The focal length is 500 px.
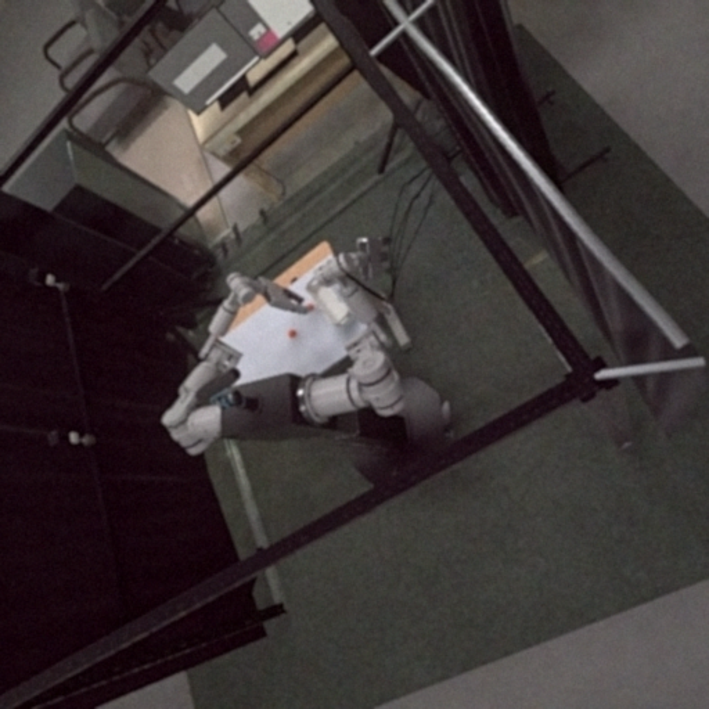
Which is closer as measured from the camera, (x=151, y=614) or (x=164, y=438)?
(x=151, y=614)

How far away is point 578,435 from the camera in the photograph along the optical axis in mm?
2386

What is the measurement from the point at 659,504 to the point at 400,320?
1.565 m

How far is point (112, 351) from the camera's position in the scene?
318.3cm

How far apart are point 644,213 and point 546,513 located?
4.980ft

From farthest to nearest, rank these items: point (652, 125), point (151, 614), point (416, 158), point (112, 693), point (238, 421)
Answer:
point (416, 158) → point (652, 125) → point (112, 693) → point (238, 421) → point (151, 614)

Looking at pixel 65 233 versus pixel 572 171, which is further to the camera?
pixel 65 233

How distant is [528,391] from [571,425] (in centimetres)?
25.9

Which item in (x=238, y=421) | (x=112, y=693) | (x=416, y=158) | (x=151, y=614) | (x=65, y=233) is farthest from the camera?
(x=416, y=158)

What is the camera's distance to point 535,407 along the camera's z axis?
94.7cm

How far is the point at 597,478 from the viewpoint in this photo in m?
2.309

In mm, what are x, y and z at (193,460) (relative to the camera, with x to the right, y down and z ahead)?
(-1060, 696, 3314)

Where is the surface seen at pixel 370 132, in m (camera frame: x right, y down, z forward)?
(0.107, -1.497, 3.399)

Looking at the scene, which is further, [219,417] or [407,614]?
[407,614]

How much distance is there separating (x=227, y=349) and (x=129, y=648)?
1298 millimetres

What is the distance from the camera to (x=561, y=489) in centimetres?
237.2

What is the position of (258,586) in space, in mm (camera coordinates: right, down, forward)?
(-586, 1412, 3071)

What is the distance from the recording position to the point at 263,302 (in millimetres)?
2641

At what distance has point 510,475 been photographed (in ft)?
8.190

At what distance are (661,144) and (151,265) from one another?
118.46 inches

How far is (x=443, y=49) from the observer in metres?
2.152

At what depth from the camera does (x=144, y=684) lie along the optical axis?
7.267 ft

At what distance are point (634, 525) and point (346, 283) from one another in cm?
165.7
